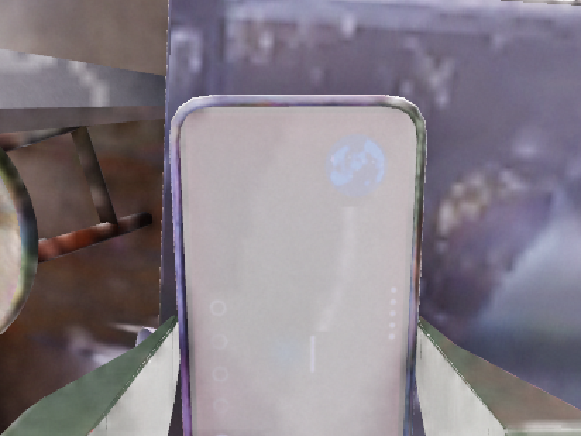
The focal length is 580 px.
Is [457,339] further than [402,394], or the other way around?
[457,339]

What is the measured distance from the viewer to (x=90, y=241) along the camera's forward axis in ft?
2.872

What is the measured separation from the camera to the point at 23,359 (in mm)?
1176

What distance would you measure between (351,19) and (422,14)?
0.026 m

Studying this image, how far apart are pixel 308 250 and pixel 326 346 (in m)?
0.033

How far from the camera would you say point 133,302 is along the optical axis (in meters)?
1.136

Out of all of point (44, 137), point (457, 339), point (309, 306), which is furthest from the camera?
point (44, 137)

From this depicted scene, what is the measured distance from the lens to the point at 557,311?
0.739 feet

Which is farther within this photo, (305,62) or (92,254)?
(92,254)

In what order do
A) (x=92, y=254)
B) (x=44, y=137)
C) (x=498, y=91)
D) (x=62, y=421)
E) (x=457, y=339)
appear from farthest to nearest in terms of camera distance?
(x=92, y=254)
(x=44, y=137)
(x=457, y=339)
(x=498, y=91)
(x=62, y=421)

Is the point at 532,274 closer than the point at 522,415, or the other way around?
the point at 522,415

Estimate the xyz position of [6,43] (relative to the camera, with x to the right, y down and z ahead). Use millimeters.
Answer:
(-521, -321, 1054)

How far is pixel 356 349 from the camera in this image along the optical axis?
0.190 m

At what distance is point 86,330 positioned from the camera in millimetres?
1154

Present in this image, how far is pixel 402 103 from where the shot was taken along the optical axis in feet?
0.560

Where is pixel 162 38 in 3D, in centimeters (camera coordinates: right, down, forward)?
(-22.9, -32.3, 103.3)

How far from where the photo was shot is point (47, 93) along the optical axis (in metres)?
0.507

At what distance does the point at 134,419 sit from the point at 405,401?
0.300 feet

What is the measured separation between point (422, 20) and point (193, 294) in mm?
127

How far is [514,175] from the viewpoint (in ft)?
0.710

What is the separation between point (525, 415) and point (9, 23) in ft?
3.777

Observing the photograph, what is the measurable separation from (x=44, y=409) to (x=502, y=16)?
19.1 cm

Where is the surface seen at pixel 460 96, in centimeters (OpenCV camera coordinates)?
(6.3, -4.5, 21.3)
